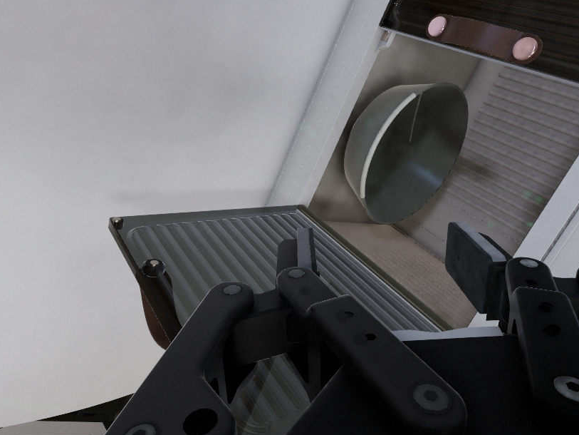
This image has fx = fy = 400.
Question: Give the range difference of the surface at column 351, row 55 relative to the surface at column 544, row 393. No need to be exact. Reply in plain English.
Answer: The distance from the camera to the surface at column 351, row 55 exceeds that to the surface at column 544, row 393 by 12 inches.

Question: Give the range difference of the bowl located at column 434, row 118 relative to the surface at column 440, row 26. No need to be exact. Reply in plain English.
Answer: The distance from the camera to the bowl located at column 434, row 118 exceeds that to the surface at column 440, row 26 by 7 inches.

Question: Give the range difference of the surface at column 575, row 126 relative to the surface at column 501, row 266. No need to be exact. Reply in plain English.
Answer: The distance from the camera to the surface at column 575, row 126 exceeds that to the surface at column 501, row 266 by 13 inches.

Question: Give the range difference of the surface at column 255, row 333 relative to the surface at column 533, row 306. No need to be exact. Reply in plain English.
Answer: The distance from the camera to the surface at column 255, row 333 exceeds that to the surface at column 533, row 306 by 1 inch.

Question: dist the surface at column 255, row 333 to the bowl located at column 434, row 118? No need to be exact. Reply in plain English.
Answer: Straight-line distance, the surface at column 255, row 333 to the bowl located at column 434, row 118: 18 inches.

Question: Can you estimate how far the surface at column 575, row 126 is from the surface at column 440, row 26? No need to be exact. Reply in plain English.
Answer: distance from the surface at column 440, row 26 to the surface at column 575, row 126 is roughly 11 inches

